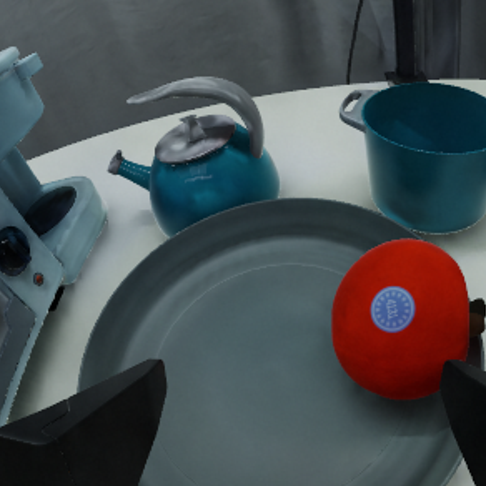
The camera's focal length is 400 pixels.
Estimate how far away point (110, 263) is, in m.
0.34
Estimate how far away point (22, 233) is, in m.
0.25
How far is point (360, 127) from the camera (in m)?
0.27
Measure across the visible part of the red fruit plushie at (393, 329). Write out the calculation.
Real size ≈ 7.8 cm
Edge pixels: (348, 375), (459, 264)
Size in the image = sqrt((459 - 348)^2 + (375 - 264)^2) = 157 px
